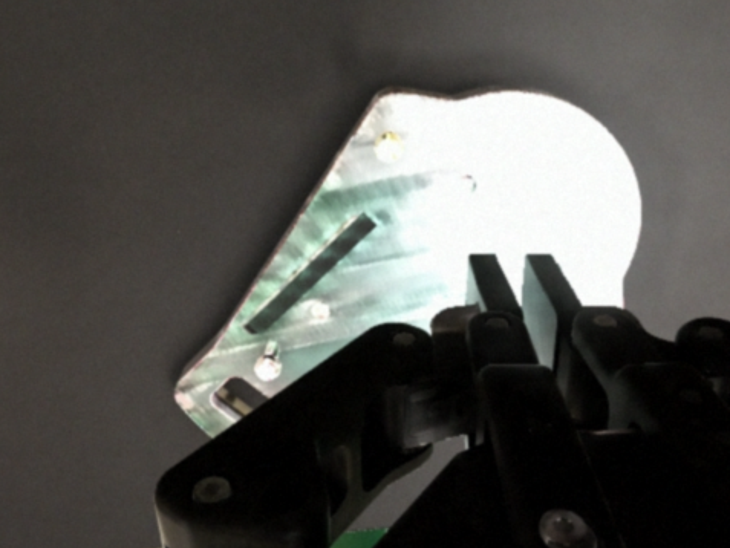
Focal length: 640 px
In camera coordinates, the spot at <591, 397> has a depth of 12.6 centimetres.
In camera coordinates, the spot at <37, 25> has a depth of 31.3 centimetres.
In camera coordinates, the spot at <155, 476> has a depth of 42.8 centimetres.
In camera coordinates, the spot at <104, 238> has a depth of 35.9 centimetres.
In camera coordinates, the spot at <533, 502> has a depth of 7.7 centimetres.
In camera coordinates, the spot at <271, 6> has a depth of 30.8 centimetres.
